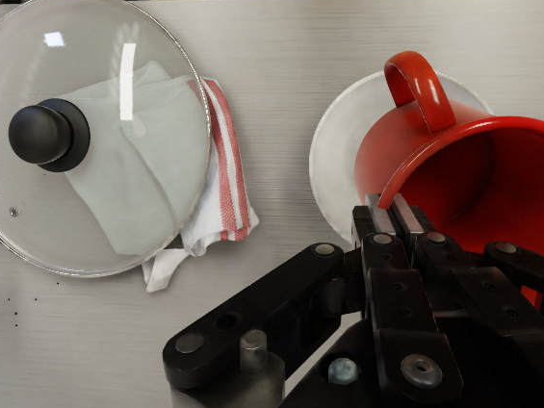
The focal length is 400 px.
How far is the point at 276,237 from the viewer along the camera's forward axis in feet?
1.188

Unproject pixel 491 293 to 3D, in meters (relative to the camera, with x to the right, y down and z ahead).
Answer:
(0.050, 0.020, 0.089)

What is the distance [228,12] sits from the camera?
337 millimetres

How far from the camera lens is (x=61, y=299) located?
0.404m

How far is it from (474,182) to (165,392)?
1.117 feet

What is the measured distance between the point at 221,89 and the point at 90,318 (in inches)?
9.90

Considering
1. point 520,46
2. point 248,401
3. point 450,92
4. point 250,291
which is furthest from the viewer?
point 520,46

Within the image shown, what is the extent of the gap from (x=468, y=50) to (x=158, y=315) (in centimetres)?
36.2

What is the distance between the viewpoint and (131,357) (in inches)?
15.83

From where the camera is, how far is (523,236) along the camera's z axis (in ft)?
0.606

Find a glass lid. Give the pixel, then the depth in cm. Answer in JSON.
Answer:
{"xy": [63, 183], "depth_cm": 34.1}

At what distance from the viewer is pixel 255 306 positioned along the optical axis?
0.318 feet

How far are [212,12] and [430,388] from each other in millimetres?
345

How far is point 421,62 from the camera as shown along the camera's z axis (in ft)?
0.490

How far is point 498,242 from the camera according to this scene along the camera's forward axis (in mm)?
115

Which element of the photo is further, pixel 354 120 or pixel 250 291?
pixel 354 120

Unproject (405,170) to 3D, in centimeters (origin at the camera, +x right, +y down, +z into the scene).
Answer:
(4.8, -1.2, 14.0)

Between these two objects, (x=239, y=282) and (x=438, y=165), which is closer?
(x=438, y=165)
